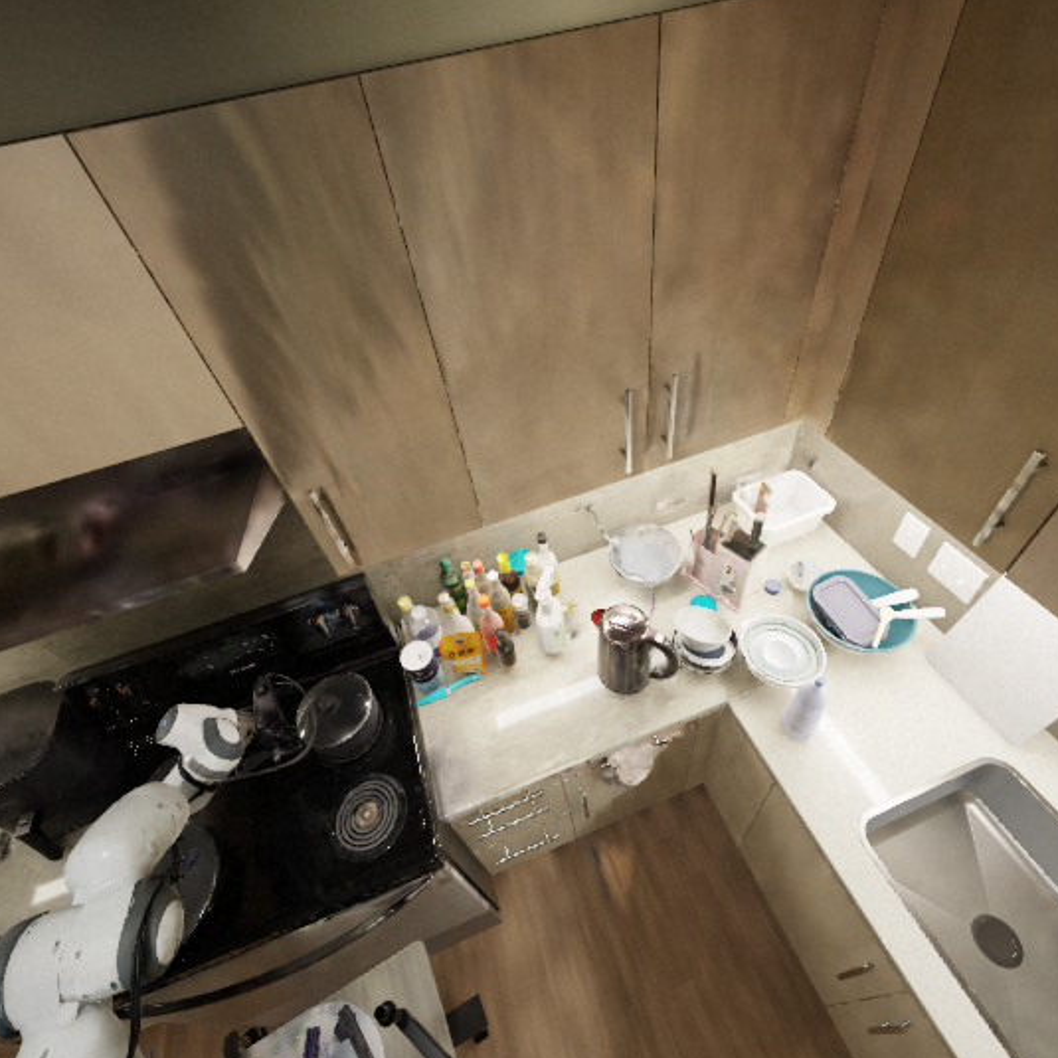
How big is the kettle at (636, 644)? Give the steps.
True size ~ 18.3 cm
Opposite edges: (597, 654), (666, 637)
Size in pixels = sqrt((666 - 597)**2 + (654 - 637)**2) = 71 px
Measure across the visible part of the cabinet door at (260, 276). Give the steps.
True size ~ 75.8 cm
Opposite edges: (212, 103), (344, 575)
Size in pixels = sqrt((344 - 212)**2 + (575 - 103)**2) = 490 px
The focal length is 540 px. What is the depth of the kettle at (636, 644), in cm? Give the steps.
Distance from the camera = focal length * true size / size in pixels = 540 * 18.3 / 71 = 139.2 cm
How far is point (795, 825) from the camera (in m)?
1.303
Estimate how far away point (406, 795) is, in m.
1.287
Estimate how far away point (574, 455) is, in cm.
109.4
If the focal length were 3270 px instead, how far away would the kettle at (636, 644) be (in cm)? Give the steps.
Distance from the camera = focal length * true size / size in pixels = 3270 * 18.3 / 71 = 842.8 cm
